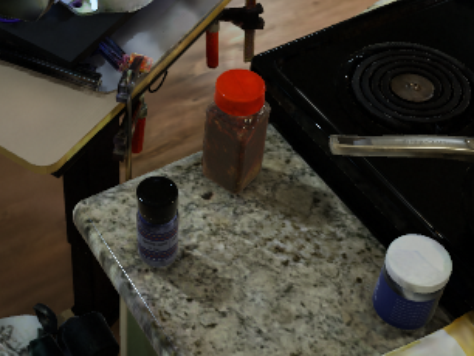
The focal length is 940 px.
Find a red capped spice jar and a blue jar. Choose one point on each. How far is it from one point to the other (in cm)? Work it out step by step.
Red capped spice jar: pixel (233, 171), depth ~ 108.9 cm
Blue jar: pixel (406, 311), depth ~ 96.3 cm
Difference across the image ~ 21.4 cm
Depth difference = 108.9 - 96.3 = 12.6 cm
Total distance = sqrt(difference across the image**2 + depth difference**2) = sqrt(21.4**2 + 12.6**2) = 24.8 cm
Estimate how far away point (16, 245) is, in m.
2.100
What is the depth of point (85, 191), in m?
1.538
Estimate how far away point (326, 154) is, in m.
1.126
